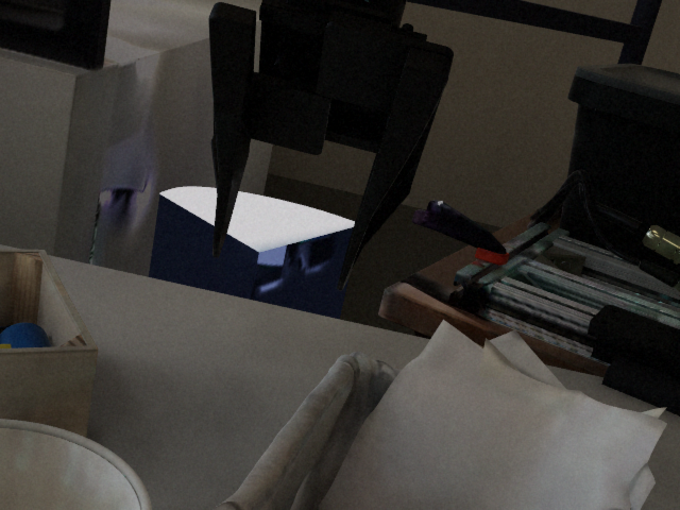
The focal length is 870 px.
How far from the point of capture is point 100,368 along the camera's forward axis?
1.778ft

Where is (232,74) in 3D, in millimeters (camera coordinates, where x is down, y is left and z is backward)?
(-86, 51, -416)

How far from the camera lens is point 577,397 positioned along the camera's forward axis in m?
0.40

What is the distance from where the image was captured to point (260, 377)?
0.57 meters

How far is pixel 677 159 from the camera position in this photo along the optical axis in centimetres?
99.2

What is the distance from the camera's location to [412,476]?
396mm

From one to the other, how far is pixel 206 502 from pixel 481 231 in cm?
47.4

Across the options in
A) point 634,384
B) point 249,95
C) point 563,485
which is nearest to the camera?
point 563,485

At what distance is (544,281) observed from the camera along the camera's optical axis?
2.801ft

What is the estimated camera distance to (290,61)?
0.44 meters

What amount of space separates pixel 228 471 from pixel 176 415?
2.30 inches

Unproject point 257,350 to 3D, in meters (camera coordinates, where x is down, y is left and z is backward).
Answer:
(0.067, 0.058, -0.611)

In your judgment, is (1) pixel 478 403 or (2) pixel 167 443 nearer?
(1) pixel 478 403

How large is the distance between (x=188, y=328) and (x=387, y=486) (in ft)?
0.86

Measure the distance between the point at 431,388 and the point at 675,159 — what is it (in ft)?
2.29

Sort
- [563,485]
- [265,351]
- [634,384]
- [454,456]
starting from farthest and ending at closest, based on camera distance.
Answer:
[634,384]
[265,351]
[454,456]
[563,485]

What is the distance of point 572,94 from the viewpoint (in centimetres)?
104.0

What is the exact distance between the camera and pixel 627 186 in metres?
1.03

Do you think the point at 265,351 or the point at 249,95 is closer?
the point at 249,95

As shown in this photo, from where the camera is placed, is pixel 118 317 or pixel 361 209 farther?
pixel 118 317

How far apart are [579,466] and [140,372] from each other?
0.950 ft

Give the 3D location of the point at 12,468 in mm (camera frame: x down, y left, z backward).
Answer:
(66, 102, -272)

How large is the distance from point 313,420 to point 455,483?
2.96 inches
